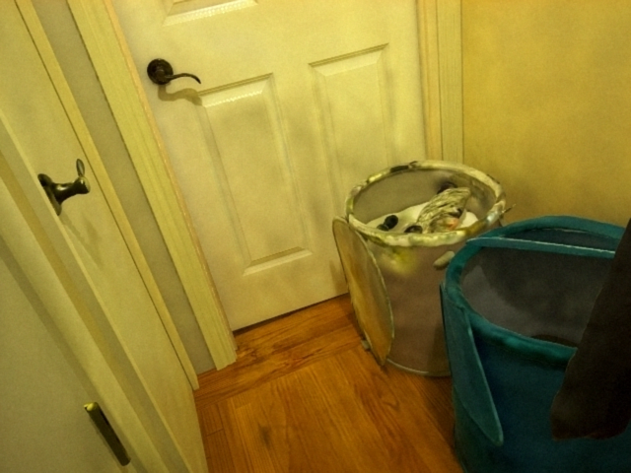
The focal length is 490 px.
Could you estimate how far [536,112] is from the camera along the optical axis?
3.980 feet

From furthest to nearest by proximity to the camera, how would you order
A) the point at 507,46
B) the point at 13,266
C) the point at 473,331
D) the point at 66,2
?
the point at 507,46
the point at 66,2
the point at 473,331
the point at 13,266

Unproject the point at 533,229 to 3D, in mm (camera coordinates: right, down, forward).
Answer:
(493, -17, 1101)

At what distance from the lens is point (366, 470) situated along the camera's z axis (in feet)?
3.998

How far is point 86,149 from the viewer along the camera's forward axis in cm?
110.8

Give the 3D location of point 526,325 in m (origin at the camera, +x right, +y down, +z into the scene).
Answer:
(0.555, 0.234, 1.279)

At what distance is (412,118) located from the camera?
153.7 centimetres

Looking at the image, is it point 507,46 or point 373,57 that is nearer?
point 507,46

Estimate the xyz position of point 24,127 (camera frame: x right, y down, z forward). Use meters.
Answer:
(-0.423, -0.158, 0.707)

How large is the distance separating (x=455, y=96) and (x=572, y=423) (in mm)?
1096

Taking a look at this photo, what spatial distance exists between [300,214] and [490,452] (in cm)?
88.5

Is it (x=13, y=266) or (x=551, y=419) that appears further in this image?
(x=551, y=419)

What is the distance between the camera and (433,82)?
144.3 centimetres

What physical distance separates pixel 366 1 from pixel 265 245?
788 millimetres

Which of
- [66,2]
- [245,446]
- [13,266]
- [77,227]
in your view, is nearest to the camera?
[13,266]

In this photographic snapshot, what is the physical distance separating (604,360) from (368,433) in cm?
89.8

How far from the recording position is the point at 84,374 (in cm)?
55.2

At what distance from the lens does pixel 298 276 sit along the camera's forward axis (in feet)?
5.576

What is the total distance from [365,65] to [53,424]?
1.238m

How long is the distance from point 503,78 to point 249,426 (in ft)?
3.879

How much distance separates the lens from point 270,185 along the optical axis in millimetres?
1509

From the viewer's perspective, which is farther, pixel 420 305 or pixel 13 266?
pixel 420 305

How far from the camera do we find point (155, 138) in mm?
1214
